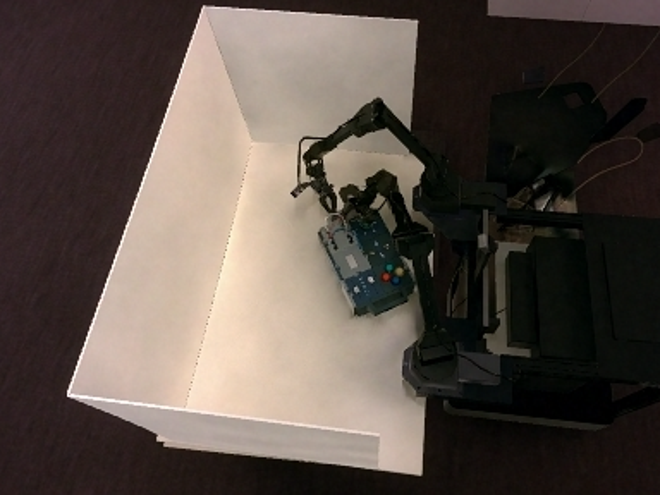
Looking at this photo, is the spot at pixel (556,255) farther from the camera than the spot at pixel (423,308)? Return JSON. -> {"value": true}
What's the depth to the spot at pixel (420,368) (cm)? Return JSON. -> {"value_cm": 139}
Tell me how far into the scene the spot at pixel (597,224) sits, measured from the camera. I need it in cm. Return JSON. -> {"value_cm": 164}
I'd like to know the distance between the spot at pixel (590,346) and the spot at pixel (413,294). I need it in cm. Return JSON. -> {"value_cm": 56}
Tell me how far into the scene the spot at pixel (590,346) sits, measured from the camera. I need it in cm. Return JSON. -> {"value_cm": 153}
